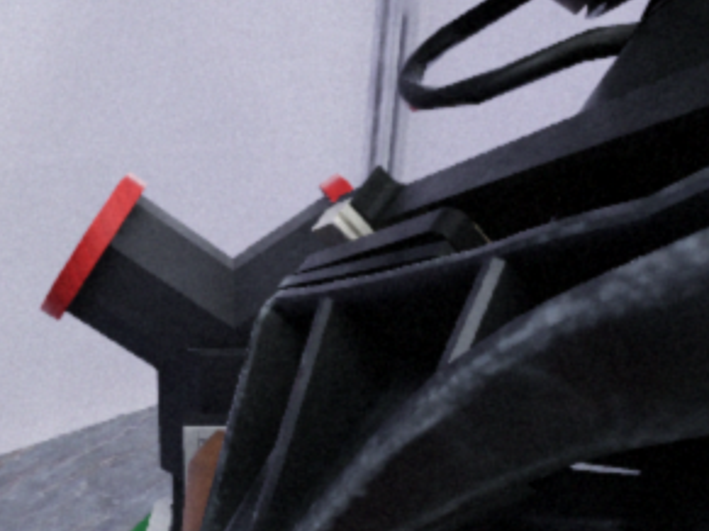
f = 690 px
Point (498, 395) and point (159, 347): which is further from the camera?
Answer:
point (159, 347)
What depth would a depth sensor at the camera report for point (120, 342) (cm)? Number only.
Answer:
20.8
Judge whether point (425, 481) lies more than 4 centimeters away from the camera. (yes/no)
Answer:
yes
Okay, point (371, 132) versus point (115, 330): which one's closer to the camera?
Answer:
point (115, 330)
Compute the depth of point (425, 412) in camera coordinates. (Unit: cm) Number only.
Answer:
8.8
